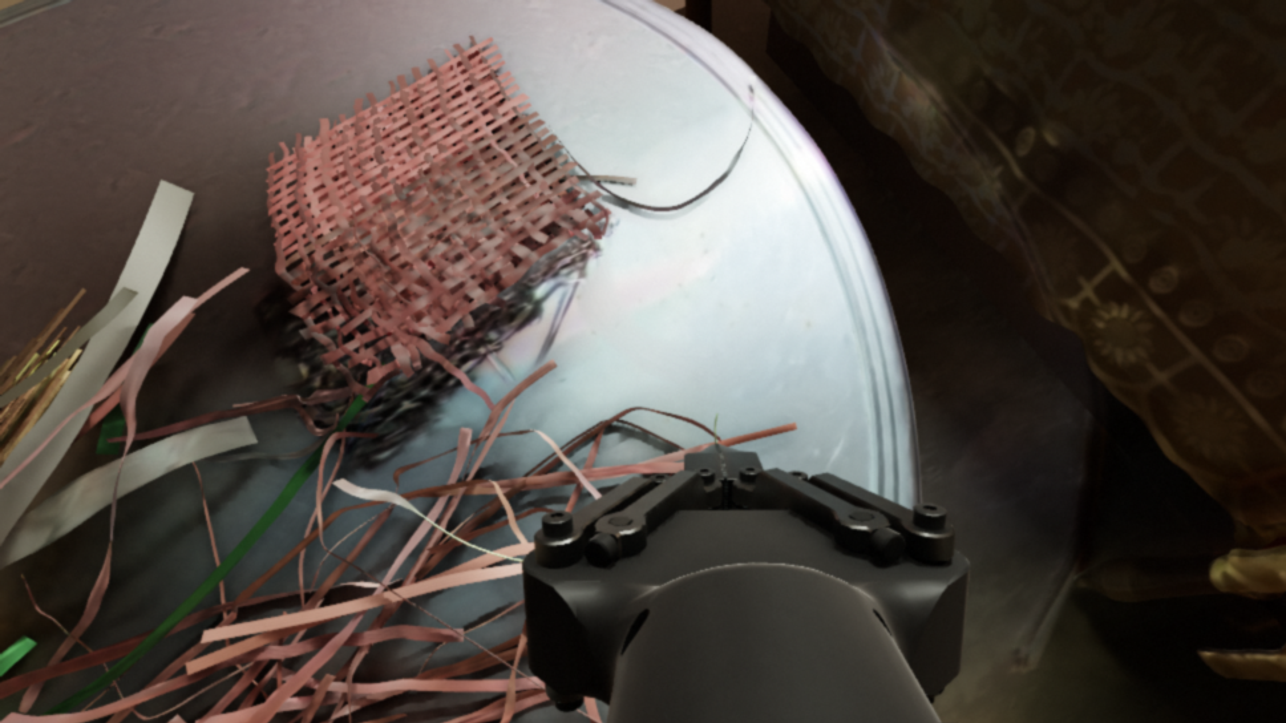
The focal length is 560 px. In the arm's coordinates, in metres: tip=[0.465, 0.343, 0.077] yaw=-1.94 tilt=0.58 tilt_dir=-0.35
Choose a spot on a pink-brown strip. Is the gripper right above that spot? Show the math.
Pink-brown strip: at (170, 685)
Spot straight below the gripper: (709, 505)
Gap right in the picture ≈ -0.287 m
Gap up in the picture ≈ -0.094 m
Picture right, in the arm's axes = (cos(yaw), sin(yaw)) = (cos(-1.94), sin(-1.94)) = (-0.361, -0.933)
Picture up, in the arm's axes = (-sin(yaw), cos(yaw)) = (0.933, -0.361)
Move = gap right × picture right + gap up × picture up = -0.287 × (-0.361, -0.933) + (-0.094) × (0.933, -0.361) = (0.016, 0.302) m
Target = tip + move = (0.465, 0.343) + (0.016, 0.302) = (0.481, 0.645) m
Length of the move = √(0.016² + 0.302²) = 0.302 m
Lined up (within 0.02 m)? 0.302 ≥ 0.02, so no
